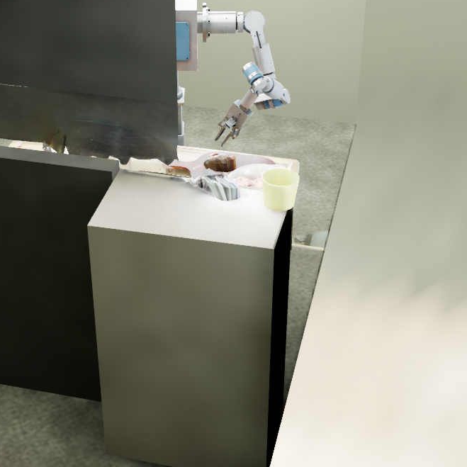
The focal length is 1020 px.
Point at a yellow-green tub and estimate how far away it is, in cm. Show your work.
Position in the image: (279, 183)
Endpoints: (280, 167), (280, 211)
Size in pixels = 211 - 167 = 44 px
Physical size: about 16.1 cm
Distance from the camera = focal length * physical size / size in pixels = 1020 * 16.1 / 44 = 373.2 cm
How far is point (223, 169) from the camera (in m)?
4.24
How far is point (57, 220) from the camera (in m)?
3.92
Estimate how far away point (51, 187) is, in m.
3.85
